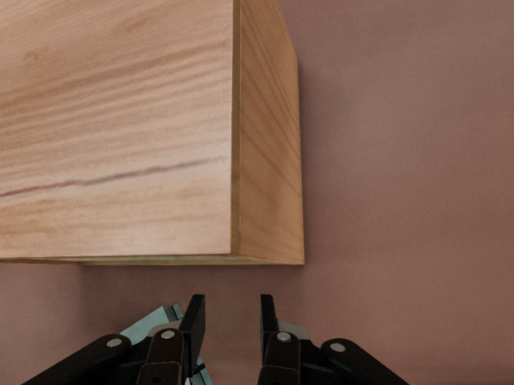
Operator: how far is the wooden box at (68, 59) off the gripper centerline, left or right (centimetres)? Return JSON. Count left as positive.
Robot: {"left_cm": 13.0}
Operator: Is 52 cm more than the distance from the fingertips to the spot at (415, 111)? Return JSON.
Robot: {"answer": true}
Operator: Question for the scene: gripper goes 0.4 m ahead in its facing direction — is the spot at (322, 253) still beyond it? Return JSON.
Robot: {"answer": false}
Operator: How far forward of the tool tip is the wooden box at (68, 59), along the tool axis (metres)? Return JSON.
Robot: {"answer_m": 0.091}
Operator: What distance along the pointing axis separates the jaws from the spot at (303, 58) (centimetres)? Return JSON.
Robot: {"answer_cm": 26.8}
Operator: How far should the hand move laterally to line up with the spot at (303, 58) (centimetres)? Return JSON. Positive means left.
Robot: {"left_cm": -7.5}
